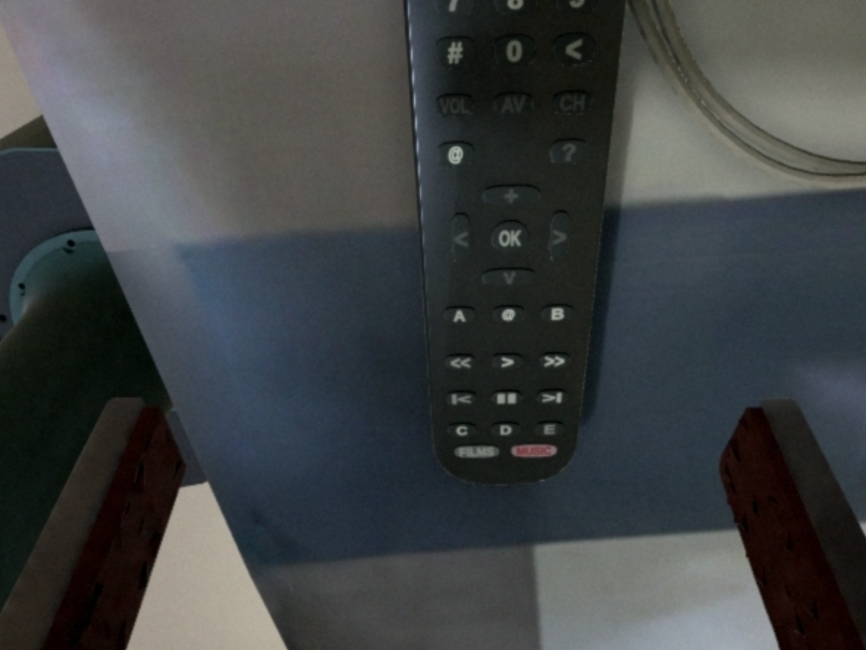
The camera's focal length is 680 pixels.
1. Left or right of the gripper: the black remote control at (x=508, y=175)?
Right
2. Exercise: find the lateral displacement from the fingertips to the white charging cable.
Right by 0.116 metres
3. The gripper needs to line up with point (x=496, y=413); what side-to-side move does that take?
Right by 0.016 metres
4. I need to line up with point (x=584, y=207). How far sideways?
Right by 0.037 metres
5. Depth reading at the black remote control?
0.186 metres
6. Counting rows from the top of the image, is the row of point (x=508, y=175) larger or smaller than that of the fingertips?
Smaller
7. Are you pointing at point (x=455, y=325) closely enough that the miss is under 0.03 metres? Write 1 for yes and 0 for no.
0
